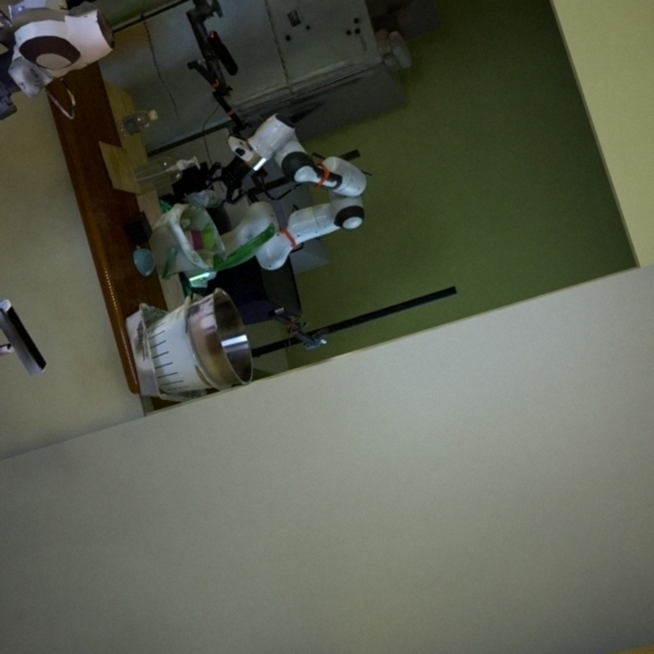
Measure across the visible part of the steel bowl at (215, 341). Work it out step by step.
True span ≈ 22.5 cm
Edge pixels: (205, 297), (234, 383)
Span in pixels = √((234 - 205)² + (383 - 297)²) = 91 px
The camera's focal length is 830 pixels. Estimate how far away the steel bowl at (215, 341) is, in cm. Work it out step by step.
Distance = focal length · true span / span in pixels = 830 · 22.5 / 91 = 205.2 cm
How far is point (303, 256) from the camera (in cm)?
461.6
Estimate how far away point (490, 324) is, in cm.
184.4
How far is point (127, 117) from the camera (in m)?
2.547
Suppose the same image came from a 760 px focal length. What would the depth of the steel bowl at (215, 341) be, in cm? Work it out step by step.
Distance = focal length · true span / span in pixels = 760 · 22.5 / 91 = 187.9 cm
